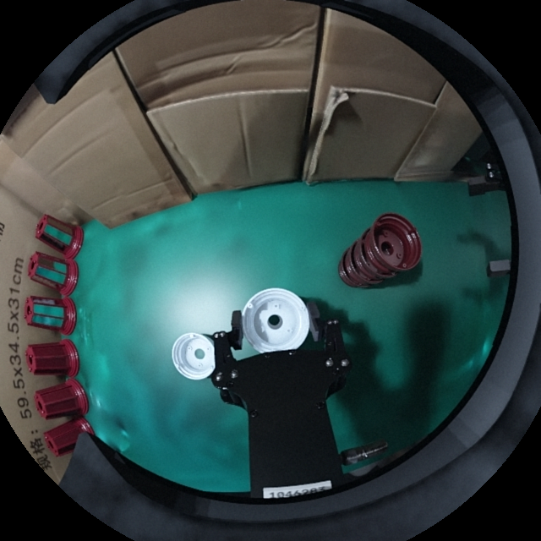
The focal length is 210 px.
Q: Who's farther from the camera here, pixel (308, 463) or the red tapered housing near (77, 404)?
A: The red tapered housing near (77, 404).
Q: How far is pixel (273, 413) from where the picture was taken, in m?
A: 0.093 m.
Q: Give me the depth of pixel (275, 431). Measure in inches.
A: 3.3 in.
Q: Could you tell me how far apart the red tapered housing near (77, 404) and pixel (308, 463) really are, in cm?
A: 41.8 cm.
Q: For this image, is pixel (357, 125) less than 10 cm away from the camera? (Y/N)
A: N.
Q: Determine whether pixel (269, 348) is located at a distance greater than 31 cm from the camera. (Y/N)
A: N.
